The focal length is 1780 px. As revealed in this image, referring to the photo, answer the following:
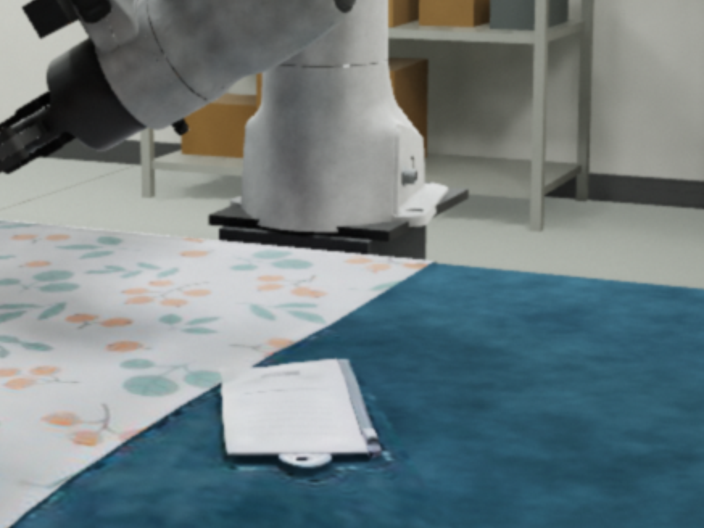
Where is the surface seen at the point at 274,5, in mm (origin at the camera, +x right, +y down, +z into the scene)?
(-51, -169, 1159)

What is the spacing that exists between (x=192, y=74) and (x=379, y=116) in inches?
13.96

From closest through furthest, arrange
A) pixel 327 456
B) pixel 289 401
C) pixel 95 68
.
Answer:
pixel 327 456 < pixel 289 401 < pixel 95 68

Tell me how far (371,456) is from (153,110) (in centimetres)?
35.3

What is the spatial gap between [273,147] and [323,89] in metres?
0.070

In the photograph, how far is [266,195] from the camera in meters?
1.532

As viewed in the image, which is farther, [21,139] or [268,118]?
[268,118]

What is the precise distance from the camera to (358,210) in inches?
59.61

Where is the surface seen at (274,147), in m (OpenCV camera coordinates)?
(-0.066, -0.100, 1.523)

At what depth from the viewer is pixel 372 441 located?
97.5cm

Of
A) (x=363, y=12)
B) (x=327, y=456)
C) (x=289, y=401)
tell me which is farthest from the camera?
(x=363, y=12)

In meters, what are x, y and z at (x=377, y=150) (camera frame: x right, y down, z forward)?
(0.022, -0.097, 1.516)

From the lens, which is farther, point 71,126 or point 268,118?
point 268,118

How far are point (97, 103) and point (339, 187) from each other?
13.46 inches

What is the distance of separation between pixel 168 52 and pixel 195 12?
33mm

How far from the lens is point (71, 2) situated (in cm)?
119.9

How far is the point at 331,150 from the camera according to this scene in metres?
1.505

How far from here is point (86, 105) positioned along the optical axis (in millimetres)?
1214

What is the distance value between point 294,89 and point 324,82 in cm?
2.8

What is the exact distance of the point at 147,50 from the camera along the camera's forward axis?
118.7cm

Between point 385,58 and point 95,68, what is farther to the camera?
point 385,58

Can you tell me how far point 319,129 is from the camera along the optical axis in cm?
150.2

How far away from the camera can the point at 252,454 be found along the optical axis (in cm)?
96.1
